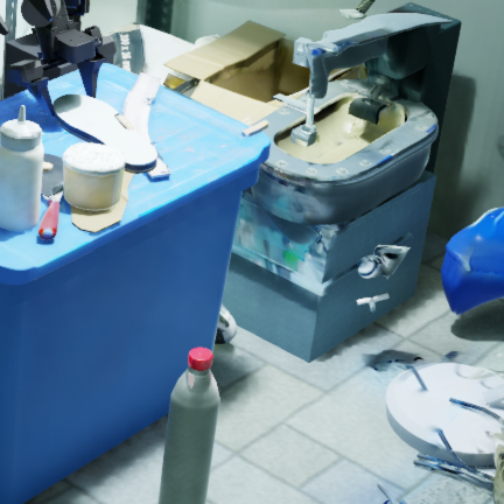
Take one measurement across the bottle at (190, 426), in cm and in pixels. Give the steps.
Real size ≈ 7.6 cm
Opposite edges: (166, 423), (215, 430)
Size in pixels = √((215 - 166)² + (430 - 423)²) = 49 px
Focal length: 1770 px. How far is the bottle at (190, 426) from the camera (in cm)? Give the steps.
Depth = focal length × real size / size in pixels = 1770 × 7.6 / 49 = 274.5 cm
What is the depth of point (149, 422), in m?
3.071
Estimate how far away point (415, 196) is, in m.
3.360
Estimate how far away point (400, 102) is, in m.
3.376
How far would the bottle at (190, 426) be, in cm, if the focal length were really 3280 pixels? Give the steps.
Depth = focal length × real size / size in pixels = 3280 × 7.6 / 49 = 508.7 cm
